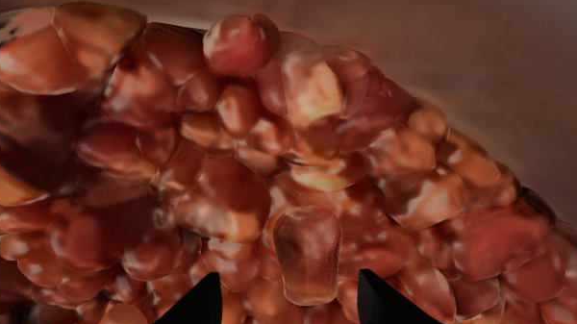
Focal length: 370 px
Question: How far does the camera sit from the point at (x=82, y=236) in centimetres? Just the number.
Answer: 12.8

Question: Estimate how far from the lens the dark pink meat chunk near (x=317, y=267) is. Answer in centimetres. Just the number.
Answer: 12.0

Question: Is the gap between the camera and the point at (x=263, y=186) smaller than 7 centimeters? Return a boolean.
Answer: False

